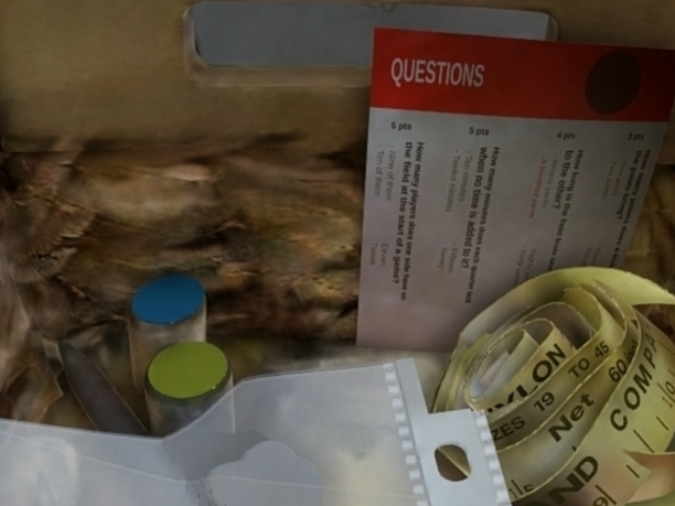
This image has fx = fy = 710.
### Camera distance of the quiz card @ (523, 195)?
15.2 cm

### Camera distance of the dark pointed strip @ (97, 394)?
16.1 cm

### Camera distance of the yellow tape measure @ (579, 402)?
12.5 cm

